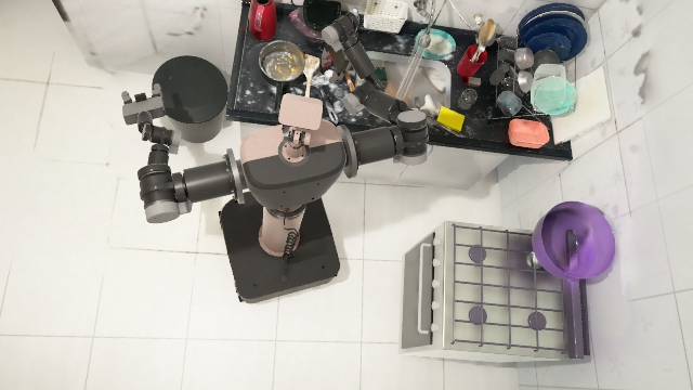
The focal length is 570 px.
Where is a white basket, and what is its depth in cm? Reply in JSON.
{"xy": [381, 17], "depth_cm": 228.3}
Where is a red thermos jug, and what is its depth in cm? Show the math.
Position in the image: (260, 14)
Endpoints: (249, 20), (276, 20)
Size in the image = 276 − 249 = 27 px
Real size ≈ 11.0 cm
Distance from the camera = focal length × real size ÷ size in the image = 570 × 11.0 ÷ 27 = 232.2 cm
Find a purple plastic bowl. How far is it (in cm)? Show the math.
Position in the image: (600, 231)
Endpoints: (531, 240), (614, 240)
Size in the image = 614 − 531 = 83 px
Real size ≈ 30.7 cm
Distance from the camera = focal length × real size ÷ size in the image = 570 × 30.7 ÷ 83 = 210.8 cm
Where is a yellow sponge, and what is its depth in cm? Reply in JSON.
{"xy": [446, 117], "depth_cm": 236.6}
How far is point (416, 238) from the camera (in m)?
3.00
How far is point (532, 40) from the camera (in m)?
2.28
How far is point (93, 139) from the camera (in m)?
2.90
